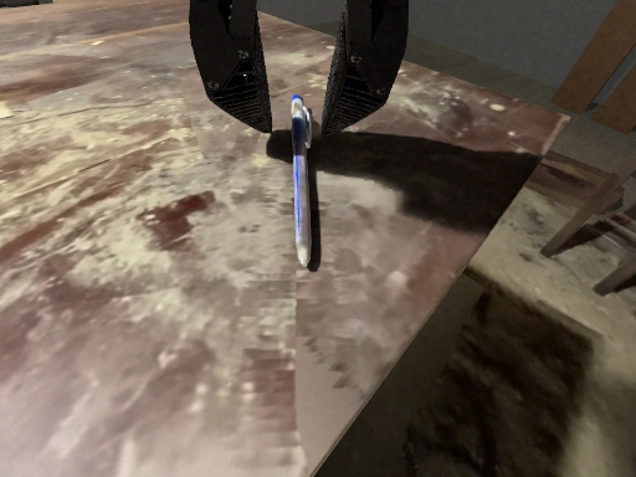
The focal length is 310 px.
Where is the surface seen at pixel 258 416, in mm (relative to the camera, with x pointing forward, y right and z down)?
(94, -18, 53)

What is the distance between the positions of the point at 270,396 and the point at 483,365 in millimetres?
1113

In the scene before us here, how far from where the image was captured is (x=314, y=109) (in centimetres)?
22.8

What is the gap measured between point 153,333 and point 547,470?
1.14m

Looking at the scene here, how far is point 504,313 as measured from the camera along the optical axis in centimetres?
113.9

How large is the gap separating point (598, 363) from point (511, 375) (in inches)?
13.03

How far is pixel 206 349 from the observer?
10.6 cm

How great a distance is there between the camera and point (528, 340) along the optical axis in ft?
3.52

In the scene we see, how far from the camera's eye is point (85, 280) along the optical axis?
12.2 centimetres

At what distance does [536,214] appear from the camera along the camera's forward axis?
1544 millimetres

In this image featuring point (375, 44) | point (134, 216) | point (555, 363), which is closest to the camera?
point (375, 44)

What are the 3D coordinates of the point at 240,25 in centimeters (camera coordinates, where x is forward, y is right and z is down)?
(11.5, -2.9, -7.9)

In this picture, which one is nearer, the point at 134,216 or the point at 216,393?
the point at 216,393

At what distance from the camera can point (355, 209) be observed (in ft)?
0.52

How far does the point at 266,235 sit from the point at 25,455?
0.10m

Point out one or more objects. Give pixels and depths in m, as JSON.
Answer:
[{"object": "brown wooden structure", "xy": [608, 188], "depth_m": 1.108}]

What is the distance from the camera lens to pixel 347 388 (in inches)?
3.96

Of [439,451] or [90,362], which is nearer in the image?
[90,362]
